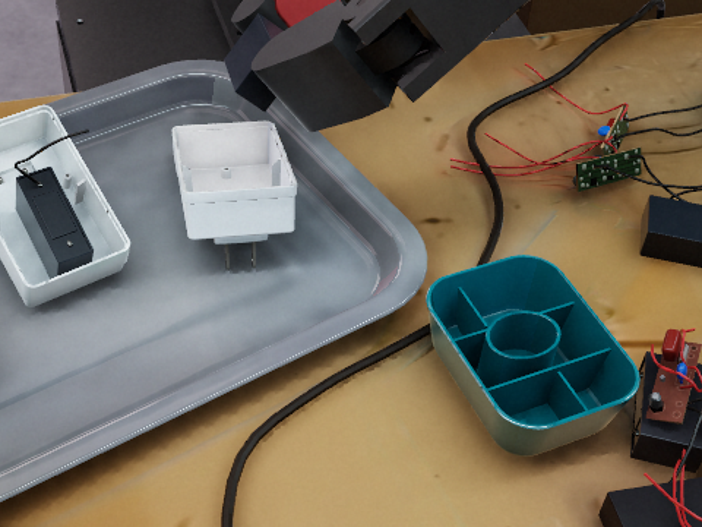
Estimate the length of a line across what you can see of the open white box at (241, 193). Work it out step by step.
Physical size ≈ 5.1 cm
Edge pixels: (182, 200), (296, 187)
Size in pixels = √((296 - 182)² + (200 - 187)²) = 115 px
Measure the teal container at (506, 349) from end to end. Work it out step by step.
Physical size ≈ 9.1 cm
Edge pixels: (473, 266), (586, 436)
Size in pixels = √((586 - 473)² + (436 - 266)²) = 204 px
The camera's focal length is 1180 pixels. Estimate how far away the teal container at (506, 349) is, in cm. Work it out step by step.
Distance from the camera = focal length × physical size / size in pixels = 1180 × 9.1 / 204 = 52.6 cm
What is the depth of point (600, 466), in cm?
49.8
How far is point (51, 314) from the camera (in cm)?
53.5
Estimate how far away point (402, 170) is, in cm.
62.4
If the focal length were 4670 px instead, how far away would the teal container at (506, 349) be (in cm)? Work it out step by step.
Distance from the camera = focal length × physical size / size in pixels = 4670 × 9.1 / 204 = 208.3 cm
